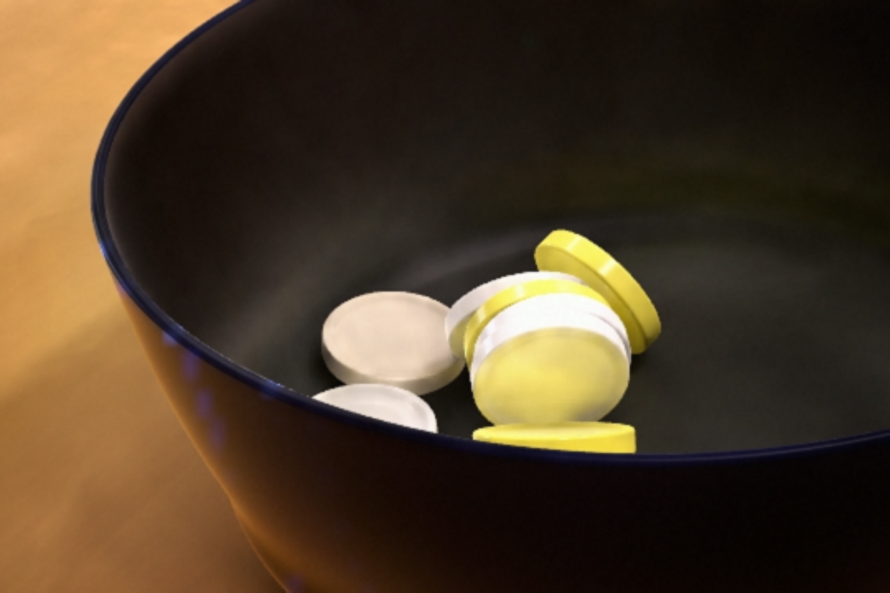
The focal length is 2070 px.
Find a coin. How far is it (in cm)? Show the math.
Position in the image: (556, 350)
Opposite edges: (471, 369), (627, 363)
Size in the image = √((627 - 471)² + (369 - 363)²) = 156 px
Physical size ≈ 2.6 cm
Depth = focal length · physical size / size in the image = 2070 · 2.6 / 156 = 34.5 cm
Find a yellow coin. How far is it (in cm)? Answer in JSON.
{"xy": [516, 294], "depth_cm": 34.5}
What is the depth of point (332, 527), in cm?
27.9
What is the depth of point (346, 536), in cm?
27.8
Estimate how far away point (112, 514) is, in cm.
35.4
